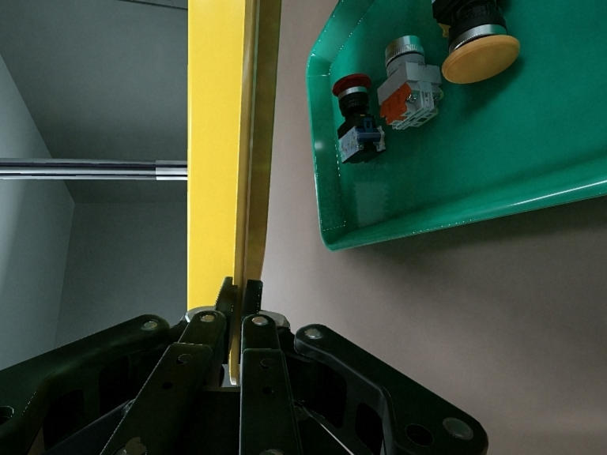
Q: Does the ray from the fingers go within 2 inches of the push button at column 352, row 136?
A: Nope
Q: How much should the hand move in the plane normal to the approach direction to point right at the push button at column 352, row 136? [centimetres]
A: right 9.0, up 7.8
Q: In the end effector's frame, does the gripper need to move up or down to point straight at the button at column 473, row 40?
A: up
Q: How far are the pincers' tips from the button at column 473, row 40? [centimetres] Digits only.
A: 18.8
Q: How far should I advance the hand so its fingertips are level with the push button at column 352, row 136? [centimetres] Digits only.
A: 17.5
